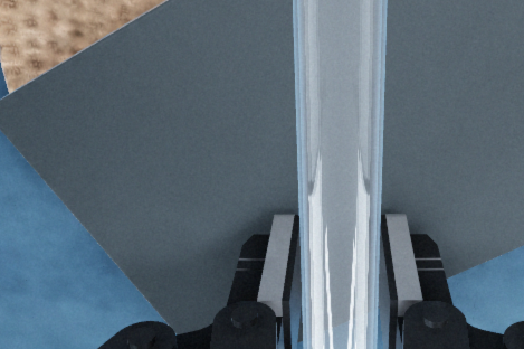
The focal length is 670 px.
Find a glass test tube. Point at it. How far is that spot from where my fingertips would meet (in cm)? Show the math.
Where the fingertips would meet: pixel (340, 260), depth ≈ 16.6 cm
Glass test tube: pixel (348, 286), depth ≈ 15.9 cm
Forward = object depth - fingertip depth = 15.9 - 16.6 = -0.7 cm
Right of the fingertips ≈ 0.2 cm
Down from the fingertips ≈ 0.5 cm
Total distance = √(forward² + right² + down²) = √((-0.7)² + 0.2² + 0.5²) = 0.9 cm
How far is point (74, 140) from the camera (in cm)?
16.4
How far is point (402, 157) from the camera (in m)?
0.166
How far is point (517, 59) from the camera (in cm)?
15.5
